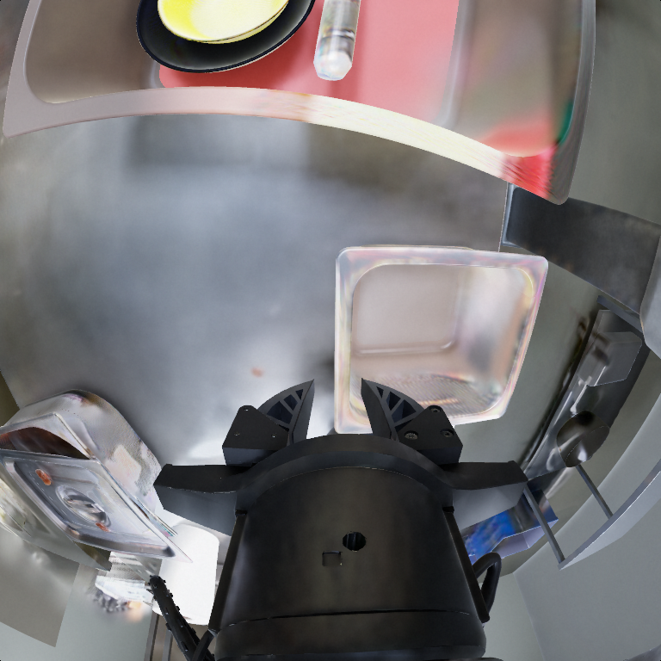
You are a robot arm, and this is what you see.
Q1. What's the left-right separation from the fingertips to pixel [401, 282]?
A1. 6.8 cm to the right

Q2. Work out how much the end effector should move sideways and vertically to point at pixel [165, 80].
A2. 16.0 cm to the left and 24.9 cm up

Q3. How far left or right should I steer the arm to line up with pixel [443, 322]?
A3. 12.4 cm to the right

